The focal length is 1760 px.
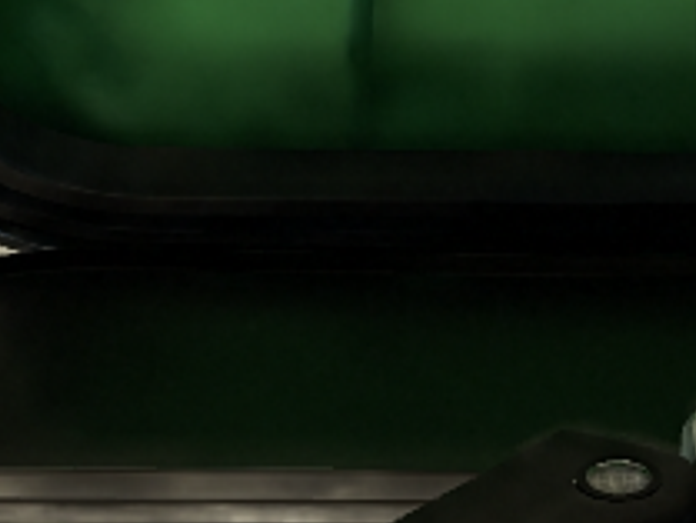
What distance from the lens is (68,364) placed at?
220 mm

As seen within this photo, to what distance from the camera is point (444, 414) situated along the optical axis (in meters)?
0.197

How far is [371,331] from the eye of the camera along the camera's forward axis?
0.769 ft

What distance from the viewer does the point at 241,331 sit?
23.5 centimetres

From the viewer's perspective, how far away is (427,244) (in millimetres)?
277

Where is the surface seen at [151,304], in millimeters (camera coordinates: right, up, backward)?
(-27, -6, -250)

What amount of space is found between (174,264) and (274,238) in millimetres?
16

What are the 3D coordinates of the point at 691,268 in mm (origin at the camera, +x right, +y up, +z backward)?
(52, -1, -266)

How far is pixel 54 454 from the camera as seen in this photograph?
0.185 meters

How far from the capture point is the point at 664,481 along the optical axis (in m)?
0.119

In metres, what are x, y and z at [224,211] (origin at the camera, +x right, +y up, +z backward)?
(-0.019, 0.008, -0.277)

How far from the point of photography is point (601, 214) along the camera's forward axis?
0.891ft

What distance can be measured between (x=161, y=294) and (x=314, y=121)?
0.042 metres

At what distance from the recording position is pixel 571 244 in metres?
0.275

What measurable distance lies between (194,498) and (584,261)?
0.113m
